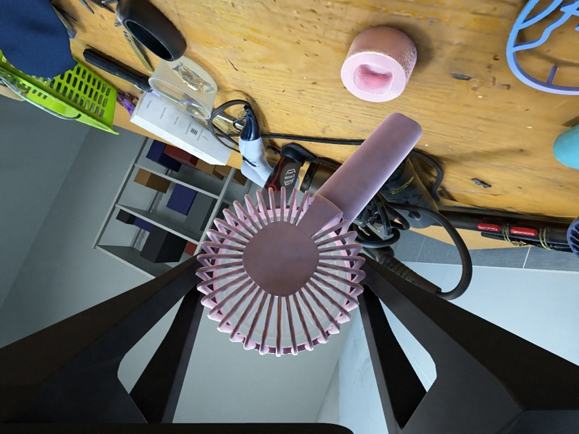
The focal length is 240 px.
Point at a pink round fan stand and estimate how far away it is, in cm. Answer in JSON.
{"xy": [387, 63], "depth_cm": 13.5}
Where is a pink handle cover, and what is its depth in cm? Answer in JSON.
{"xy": [397, 135], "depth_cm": 12.9}
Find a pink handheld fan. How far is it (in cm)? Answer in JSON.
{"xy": [284, 253], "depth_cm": 9.1}
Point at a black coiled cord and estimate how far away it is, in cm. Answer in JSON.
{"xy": [363, 215], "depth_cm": 24.1}
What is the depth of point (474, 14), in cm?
11.2
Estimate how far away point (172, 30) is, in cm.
20.4
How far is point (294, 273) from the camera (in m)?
0.088
